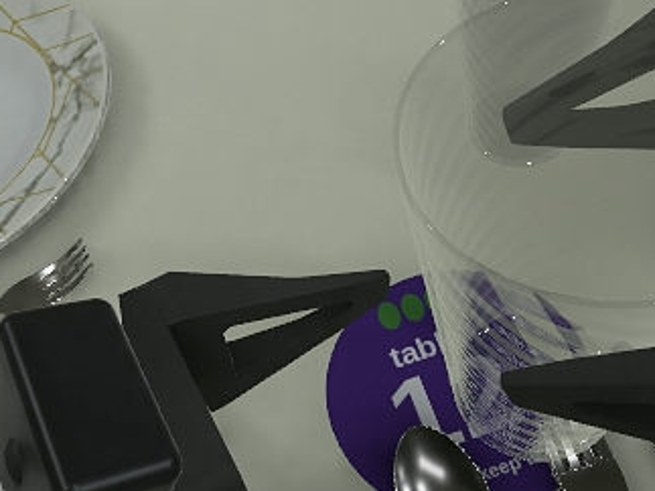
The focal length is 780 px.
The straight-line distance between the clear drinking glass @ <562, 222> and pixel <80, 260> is 290 millimetres.
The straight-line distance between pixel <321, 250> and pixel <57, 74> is 218 millimetres.
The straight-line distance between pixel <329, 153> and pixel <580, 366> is 303 millimetres.
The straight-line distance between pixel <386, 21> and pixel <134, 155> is 182 millimetres.
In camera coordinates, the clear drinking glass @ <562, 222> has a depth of 255 millimetres.
